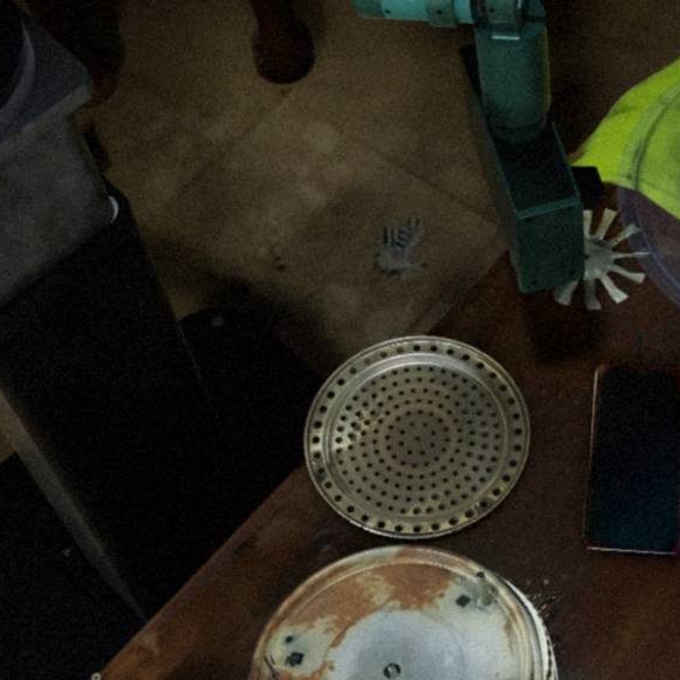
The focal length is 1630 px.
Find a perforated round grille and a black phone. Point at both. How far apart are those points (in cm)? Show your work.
Perforated round grille: pixel (331, 432), depth: about 125.1 cm
Black phone: pixel (655, 425), depth: about 122.0 cm
Difference in the image plane: about 24.5 cm
Depth difference = 125.1 - 122.0 = 3.1 cm
Straight-line distance = sqrt(difference in the image plane^2 + depth difference^2) = sqrt(24.5^2 + 3.1^2) = 24.7 cm
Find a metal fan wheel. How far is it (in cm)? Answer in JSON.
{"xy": [595, 244], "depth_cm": 131.5}
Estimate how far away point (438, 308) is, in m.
2.191
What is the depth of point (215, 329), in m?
1.746
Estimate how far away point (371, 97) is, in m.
2.386
